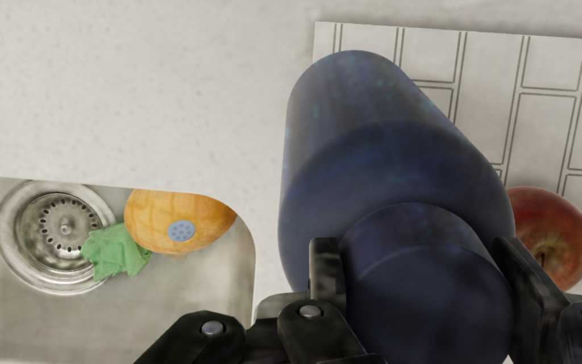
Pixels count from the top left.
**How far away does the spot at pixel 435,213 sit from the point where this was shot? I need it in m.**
0.16 m

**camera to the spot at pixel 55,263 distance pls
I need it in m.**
0.63 m

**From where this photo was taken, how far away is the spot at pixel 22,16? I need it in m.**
0.39 m

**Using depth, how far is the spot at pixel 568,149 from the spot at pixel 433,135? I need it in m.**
0.26 m

